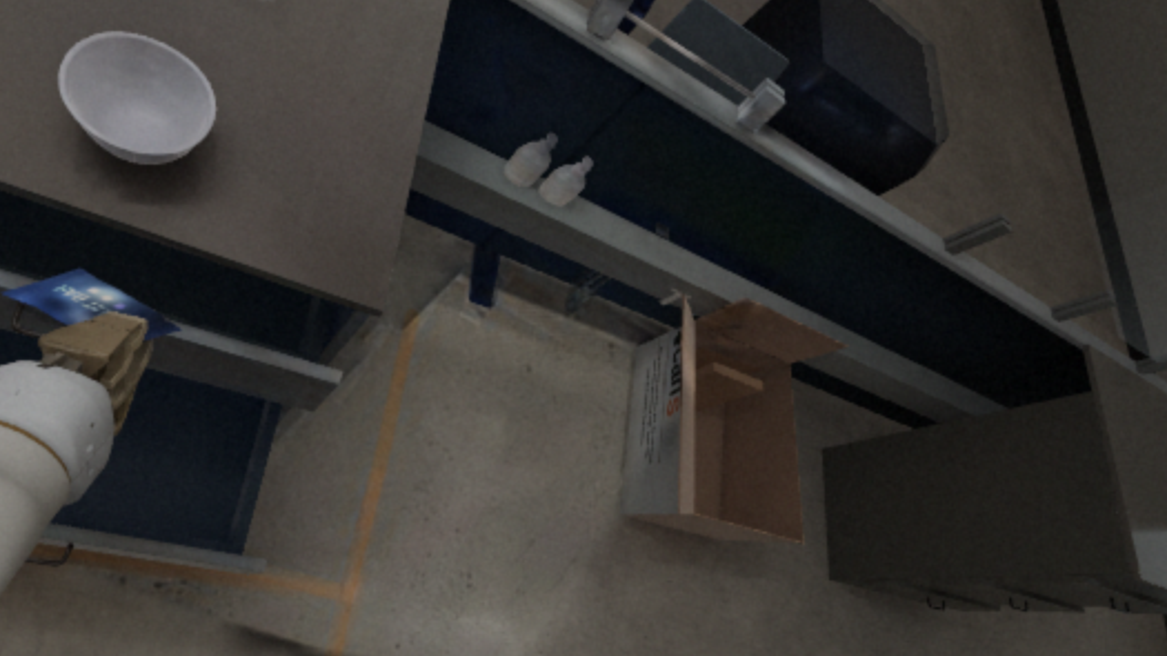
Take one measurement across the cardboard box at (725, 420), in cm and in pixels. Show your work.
True size ≈ 66.6 cm
Opposite edges: (700, 534), (752, 300)
Apparent size = √((752 - 700)² + (534 - 300)²) = 240 px
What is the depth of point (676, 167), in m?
1.421
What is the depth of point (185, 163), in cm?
69.7
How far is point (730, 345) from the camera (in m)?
1.939
